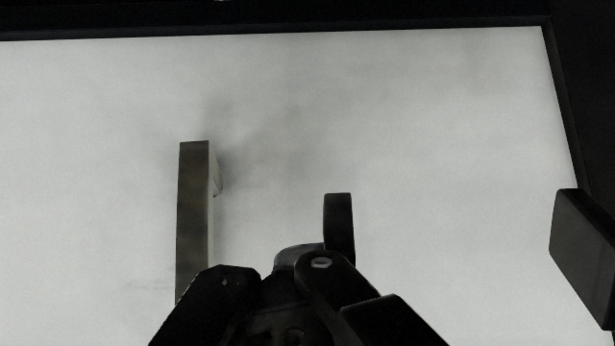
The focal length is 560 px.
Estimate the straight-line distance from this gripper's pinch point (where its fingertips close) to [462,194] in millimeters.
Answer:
82

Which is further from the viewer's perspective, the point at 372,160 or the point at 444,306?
the point at 372,160

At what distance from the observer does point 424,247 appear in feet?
0.774

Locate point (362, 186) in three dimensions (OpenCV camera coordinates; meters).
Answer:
(0.024, 0.006, 0.247)

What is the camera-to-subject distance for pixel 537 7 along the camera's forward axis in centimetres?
27.6

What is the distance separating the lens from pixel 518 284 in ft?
0.752

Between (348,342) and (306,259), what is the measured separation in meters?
0.028

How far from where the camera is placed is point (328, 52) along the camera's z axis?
276 millimetres

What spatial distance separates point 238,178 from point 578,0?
0.188m

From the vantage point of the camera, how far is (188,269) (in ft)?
0.658

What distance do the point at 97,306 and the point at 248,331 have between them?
139 millimetres

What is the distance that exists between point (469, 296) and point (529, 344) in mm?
29

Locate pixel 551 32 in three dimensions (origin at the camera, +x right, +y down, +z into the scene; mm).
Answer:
(119, -69, 274)

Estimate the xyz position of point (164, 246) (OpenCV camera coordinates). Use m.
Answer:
(-0.061, 0.031, 0.238)

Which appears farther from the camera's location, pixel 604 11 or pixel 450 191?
pixel 604 11

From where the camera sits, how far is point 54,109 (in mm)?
266

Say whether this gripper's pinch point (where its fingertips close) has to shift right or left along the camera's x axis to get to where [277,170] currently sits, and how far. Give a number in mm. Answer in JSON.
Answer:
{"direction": "left", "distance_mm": 55}

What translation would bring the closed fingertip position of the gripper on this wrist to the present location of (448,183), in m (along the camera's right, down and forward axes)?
(0.020, -0.008, 0.079)

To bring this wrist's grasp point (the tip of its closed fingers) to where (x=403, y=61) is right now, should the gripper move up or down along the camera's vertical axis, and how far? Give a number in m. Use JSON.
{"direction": "up", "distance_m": 0.067}

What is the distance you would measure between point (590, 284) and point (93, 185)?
20.0 centimetres

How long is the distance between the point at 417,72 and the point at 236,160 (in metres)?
0.097

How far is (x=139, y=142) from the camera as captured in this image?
25.8 centimetres

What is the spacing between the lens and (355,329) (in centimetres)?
9.2

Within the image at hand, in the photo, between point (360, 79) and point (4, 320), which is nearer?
point (4, 320)

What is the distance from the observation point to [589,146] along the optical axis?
0.246m
